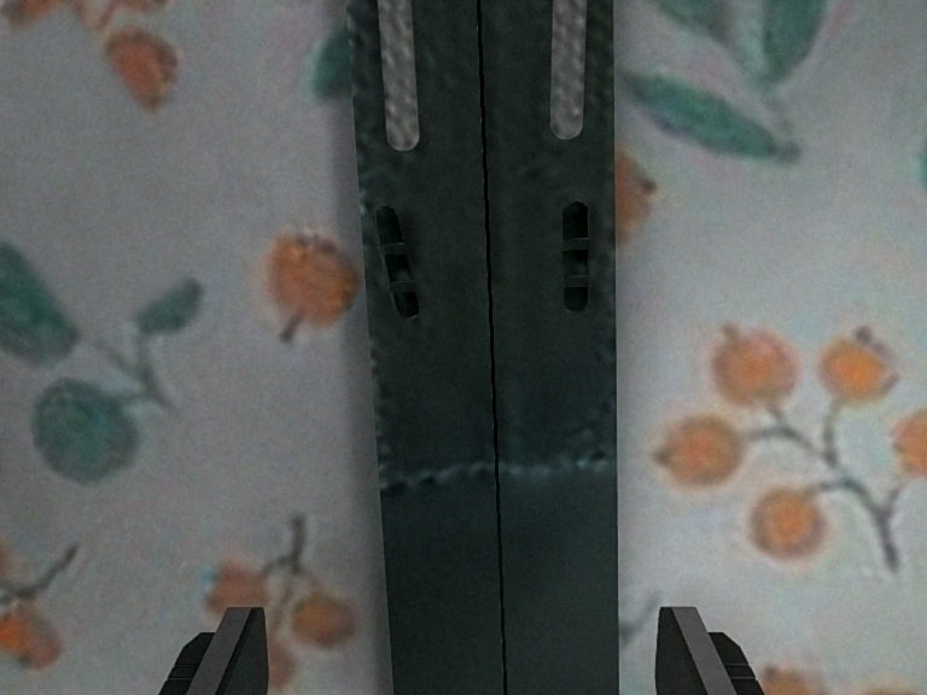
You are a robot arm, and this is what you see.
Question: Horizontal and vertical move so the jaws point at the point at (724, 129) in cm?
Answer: Right 6.6 centimeters, then up 10.4 centimeters

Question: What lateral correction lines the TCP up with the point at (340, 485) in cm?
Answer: Left 3.4 centimeters

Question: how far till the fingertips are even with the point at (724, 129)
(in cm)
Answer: 5.9 centimeters

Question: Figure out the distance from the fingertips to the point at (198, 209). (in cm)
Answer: 12.8 centimeters

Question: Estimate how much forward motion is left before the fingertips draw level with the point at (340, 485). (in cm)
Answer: 6.0 centimeters

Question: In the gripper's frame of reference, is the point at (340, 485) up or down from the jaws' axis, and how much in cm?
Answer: Up 0.7 centimeters

